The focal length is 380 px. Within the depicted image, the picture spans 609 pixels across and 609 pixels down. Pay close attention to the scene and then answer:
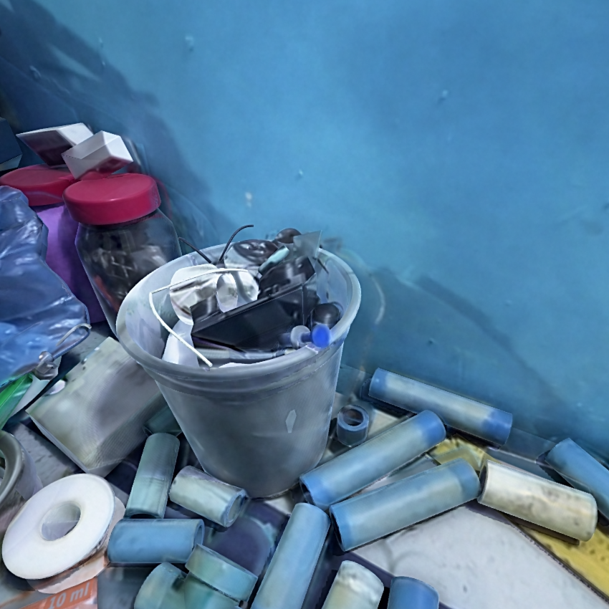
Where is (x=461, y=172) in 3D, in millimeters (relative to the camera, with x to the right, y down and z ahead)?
(85, -71, 202)

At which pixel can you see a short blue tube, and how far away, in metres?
(160, 542), 0.202 metres

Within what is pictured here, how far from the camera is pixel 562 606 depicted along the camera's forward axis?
189 mm

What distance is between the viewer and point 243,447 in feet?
0.642

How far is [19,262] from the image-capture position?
10.07 inches

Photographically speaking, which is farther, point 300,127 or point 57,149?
point 57,149

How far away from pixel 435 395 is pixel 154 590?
205 millimetres

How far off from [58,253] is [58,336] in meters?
0.097

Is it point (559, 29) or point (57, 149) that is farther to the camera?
point (57, 149)

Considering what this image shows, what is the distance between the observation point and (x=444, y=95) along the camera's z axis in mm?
187

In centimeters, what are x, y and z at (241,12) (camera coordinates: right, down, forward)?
(-3.5, -16.4, 21.7)

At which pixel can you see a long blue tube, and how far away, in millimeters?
(304, 524), 204 millimeters

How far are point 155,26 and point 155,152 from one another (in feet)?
0.283

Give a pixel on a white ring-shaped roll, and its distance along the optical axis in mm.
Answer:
[69, 555], 195 mm

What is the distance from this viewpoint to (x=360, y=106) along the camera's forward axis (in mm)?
210

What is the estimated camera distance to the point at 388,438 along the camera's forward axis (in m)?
0.245

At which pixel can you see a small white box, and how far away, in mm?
(99, 155), 305 mm

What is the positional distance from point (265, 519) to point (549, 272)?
22.1 centimetres

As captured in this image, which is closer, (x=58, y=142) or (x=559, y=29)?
(x=559, y=29)

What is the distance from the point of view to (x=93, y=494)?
0.721ft

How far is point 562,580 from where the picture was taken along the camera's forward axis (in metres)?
0.197
